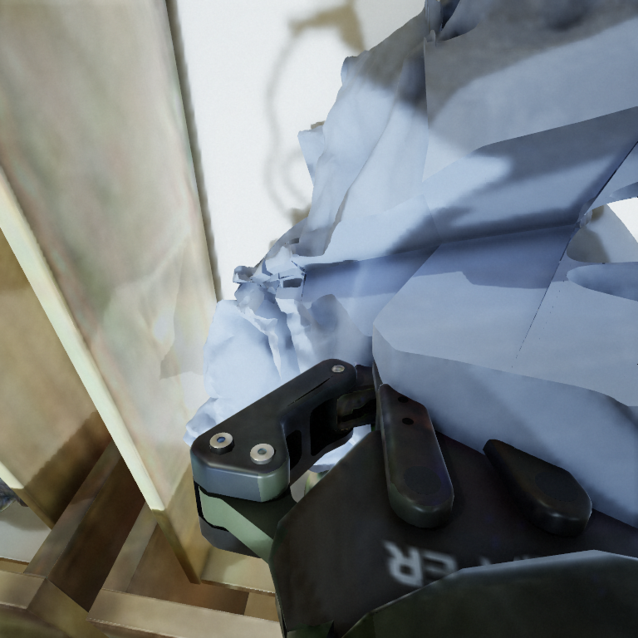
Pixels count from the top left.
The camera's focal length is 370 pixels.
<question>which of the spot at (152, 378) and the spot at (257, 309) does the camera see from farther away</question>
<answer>the spot at (152, 378)</answer>
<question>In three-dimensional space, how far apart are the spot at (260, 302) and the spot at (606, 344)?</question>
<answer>13.4 cm</answer>
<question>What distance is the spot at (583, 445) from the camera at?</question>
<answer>6.9 cm</answer>
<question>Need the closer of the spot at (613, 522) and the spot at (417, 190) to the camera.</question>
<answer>the spot at (613, 522)</answer>
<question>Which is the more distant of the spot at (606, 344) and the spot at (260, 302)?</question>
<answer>the spot at (260, 302)</answer>
